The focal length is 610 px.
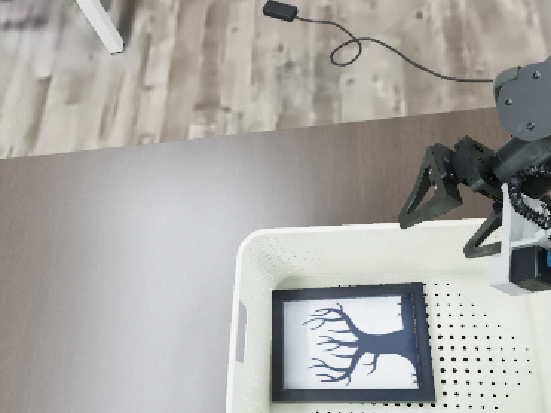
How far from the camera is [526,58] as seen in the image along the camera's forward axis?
187.8cm

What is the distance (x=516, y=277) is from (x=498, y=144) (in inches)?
17.85

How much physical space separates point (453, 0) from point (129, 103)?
1.137 meters

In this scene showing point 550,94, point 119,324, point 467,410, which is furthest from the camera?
point 119,324

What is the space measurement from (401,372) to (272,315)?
18.4 cm

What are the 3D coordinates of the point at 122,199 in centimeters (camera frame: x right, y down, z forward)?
(-26.1, -1.2, 102.0)

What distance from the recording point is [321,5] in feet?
7.061

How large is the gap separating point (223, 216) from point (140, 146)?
222 mm

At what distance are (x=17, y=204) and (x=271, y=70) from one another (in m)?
1.191

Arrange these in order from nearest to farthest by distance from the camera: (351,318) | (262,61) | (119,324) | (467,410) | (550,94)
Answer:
(550,94), (467,410), (351,318), (119,324), (262,61)

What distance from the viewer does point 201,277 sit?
925 mm

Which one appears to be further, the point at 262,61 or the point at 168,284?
the point at 262,61

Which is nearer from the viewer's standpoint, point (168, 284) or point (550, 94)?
point (550, 94)

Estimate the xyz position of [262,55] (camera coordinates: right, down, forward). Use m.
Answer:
(-0.049, -0.520, 2.107)

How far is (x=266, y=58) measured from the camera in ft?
6.878

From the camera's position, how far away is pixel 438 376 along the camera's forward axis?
790 millimetres

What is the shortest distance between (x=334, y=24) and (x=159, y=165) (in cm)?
125.0

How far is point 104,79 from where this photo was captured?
222.2 cm

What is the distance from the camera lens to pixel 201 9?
7.462 ft

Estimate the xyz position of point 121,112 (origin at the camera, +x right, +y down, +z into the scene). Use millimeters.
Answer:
(-552, -337, 2131)

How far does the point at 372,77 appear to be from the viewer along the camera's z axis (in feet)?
6.449

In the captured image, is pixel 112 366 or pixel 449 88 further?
pixel 449 88

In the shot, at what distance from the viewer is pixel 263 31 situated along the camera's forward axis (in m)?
2.155
